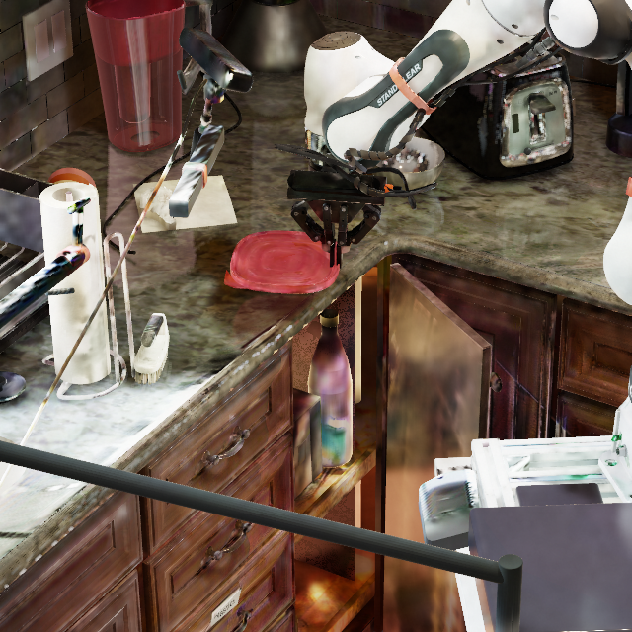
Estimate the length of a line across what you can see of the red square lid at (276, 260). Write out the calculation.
Actual size ≈ 15.8 cm
Endpoints: (231, 258), (339, 265)
Apparent size = √((339 − 231)² + (265 − 258)²) = 108 px
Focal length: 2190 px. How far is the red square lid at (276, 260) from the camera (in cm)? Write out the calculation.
Depth = focal length × actual size ÷ apparent size = 2190 × 15.8 ÷ 108 = 320.4 cm
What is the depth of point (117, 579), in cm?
293.8
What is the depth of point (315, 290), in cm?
309.8
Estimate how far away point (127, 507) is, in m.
2.90
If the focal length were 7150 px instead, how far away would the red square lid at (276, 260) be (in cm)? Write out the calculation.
Depth = focal length × actual size ÷ apparent size = 7150 × 15.8 ÷ 108 = 1046.0 cm
